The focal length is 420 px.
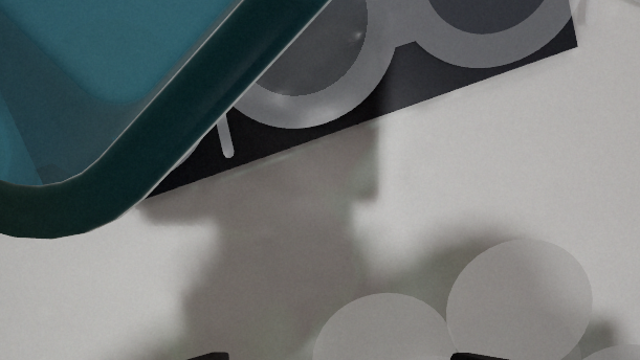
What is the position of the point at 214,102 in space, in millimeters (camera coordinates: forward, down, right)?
(78, -15, -20)

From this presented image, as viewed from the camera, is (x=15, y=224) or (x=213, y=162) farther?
(x=213, y=162)

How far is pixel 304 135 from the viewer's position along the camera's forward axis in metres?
0.165

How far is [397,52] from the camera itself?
0.164 meters

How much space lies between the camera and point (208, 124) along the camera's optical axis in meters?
0.080

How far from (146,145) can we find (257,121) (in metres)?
0.086

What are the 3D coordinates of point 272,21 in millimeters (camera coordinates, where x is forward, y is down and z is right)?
(76, -28, -9)

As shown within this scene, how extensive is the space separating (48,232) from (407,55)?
0.134 metres

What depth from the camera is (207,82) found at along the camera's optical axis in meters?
0.077

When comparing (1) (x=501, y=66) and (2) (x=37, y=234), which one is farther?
(1) (x=501, y=66)

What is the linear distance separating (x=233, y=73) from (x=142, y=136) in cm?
2.1

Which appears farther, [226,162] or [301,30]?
[226,162]

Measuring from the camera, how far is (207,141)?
162mm

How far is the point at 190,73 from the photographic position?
7.7cm

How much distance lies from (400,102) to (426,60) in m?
0.018

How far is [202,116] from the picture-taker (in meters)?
0.078

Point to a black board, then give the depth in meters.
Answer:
[409, 68], 0.165 meters

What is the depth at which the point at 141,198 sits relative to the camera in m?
0.083

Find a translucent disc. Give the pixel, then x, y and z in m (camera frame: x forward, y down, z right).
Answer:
(344, 355), at (0.181, 0.075, 0.010)
